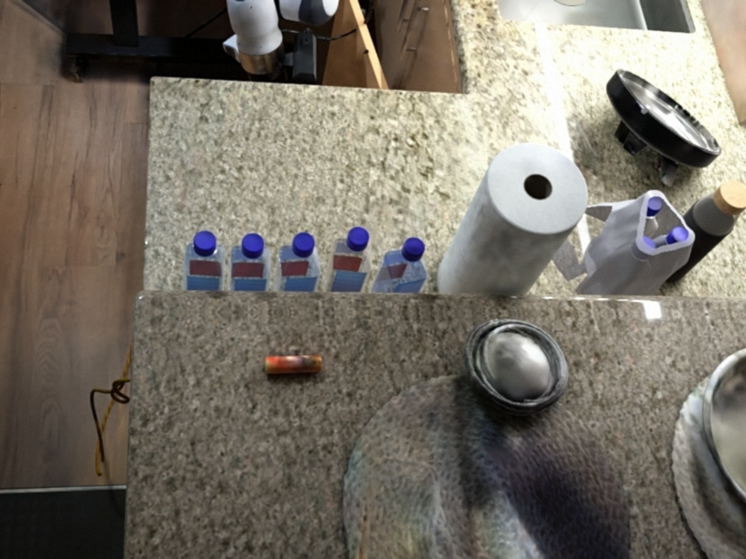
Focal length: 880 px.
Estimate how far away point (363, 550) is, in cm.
109.3
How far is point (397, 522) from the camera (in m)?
1.12
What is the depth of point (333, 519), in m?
1.11
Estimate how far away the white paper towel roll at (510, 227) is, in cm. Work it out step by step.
Real size: about 13.9 cm
Edges: (468, 206), (557, 251)
Apparent size = sqrt((557 - 468)^2 + (251 - 206)^2) = 100 px
Distance from the camera = focal length * real size / apparent size = 880 * 13.9 / 100 = 122.3 cm
